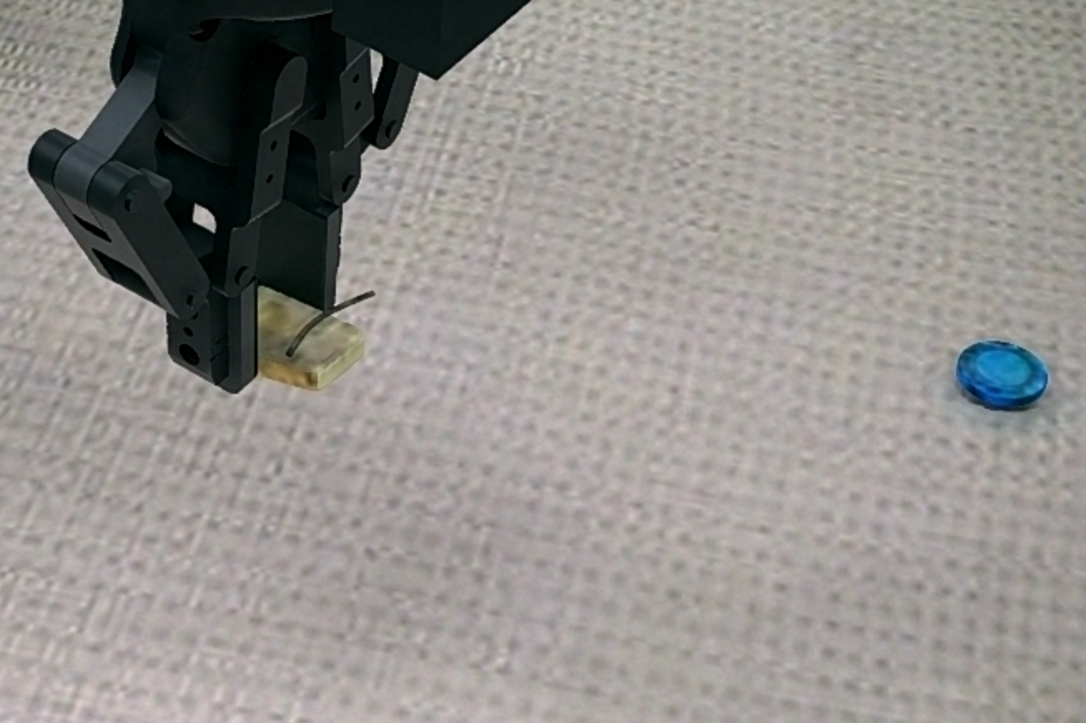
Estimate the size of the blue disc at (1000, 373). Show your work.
True span ≈ 3.0 cm
Edge pixels: (957, 359), (1045, 388)
Span in pixels = √((1045 - 957)² + (388 - 359)²) = 93 px
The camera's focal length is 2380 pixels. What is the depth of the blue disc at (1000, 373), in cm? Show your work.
Depth = focal length · true span / span in pixels = 2380 · 3.0 / 93 = 76.8 cm
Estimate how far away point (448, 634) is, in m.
0.681
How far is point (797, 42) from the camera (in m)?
0.926
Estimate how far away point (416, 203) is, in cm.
83.2
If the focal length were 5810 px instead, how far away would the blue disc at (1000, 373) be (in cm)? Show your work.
Depth = focal length · true span / span in pixels = 5810 · 3.0 / 93 = 187.4 cm
